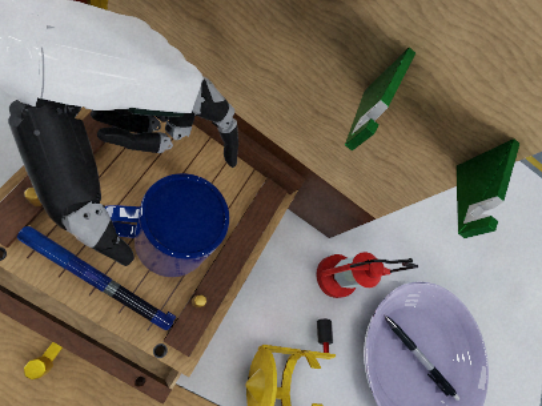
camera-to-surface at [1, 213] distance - 29 cm
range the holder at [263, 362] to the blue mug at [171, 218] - 19 cm
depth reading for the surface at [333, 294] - 43 cm
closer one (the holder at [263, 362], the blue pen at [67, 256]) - the blue pen
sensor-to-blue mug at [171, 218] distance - 25 cm
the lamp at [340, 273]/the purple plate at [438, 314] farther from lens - the purple plate
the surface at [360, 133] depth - 20 cm
